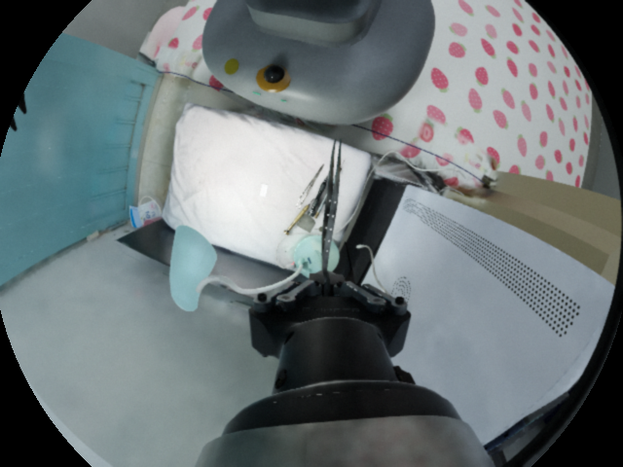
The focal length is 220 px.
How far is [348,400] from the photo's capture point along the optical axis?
0.109 feet

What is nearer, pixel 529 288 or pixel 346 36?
pixel 529 288

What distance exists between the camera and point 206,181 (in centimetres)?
54.3

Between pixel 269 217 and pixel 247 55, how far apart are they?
15.60 inches

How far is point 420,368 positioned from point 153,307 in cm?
67.3

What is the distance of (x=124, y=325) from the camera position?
1.327 feet

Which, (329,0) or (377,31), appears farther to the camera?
(377,31)

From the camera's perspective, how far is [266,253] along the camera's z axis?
1.963 feet

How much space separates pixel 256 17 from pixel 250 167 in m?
0.36

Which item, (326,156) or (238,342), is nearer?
(326,156)

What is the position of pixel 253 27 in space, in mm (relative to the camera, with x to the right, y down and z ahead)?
(-122, -434, 311)

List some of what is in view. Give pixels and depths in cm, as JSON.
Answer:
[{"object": "white pillow", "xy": [240, 218], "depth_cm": 57.1}, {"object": "mint green desk lamp", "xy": [183, 266], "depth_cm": 29.1}]

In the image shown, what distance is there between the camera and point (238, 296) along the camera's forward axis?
736 millimetres

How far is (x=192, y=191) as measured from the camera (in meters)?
0.55

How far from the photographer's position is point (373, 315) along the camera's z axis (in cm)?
11.3

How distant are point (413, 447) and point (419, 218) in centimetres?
36.6

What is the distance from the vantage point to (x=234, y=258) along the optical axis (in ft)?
2.25

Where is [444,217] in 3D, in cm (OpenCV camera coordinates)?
(18.6, -2.2, 27.0)
